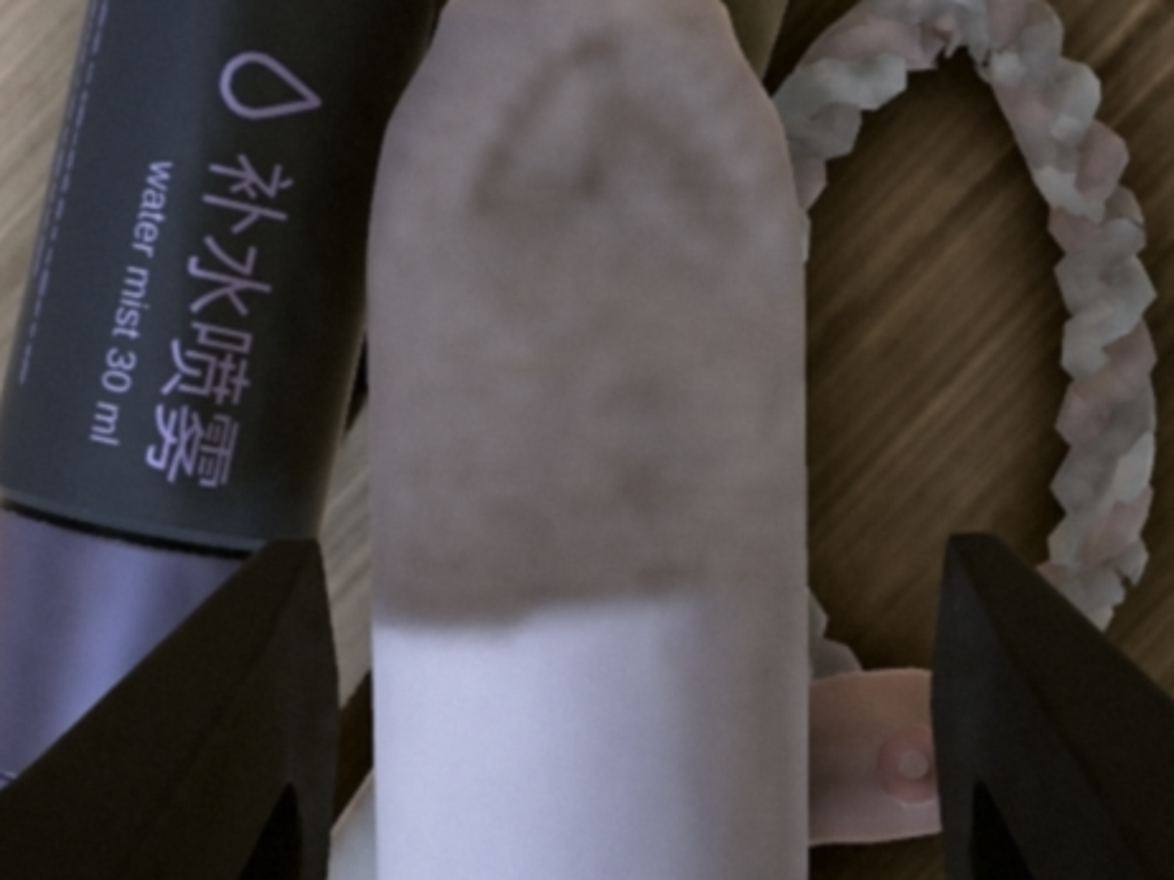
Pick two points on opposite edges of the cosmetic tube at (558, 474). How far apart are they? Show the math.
True size ≈ 3.3 cm
Opposite edges: (369, 476), (805, 473)
Apparent size = √((805 − 369)² + (476 − 473)²) = 436 px
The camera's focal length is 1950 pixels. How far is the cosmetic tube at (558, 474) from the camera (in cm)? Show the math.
Distance = focal length × true size ÷ apparent size = 1950 × 3.3 ÷ 436 = 14.8 cm
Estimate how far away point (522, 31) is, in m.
0.136
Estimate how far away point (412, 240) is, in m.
0.143
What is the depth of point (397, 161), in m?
0.143
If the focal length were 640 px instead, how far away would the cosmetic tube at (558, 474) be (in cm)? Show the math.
Distance = focal length × true size ÷ apparent size = 640 × 3.3 ÷ 436 = 4.8 cm
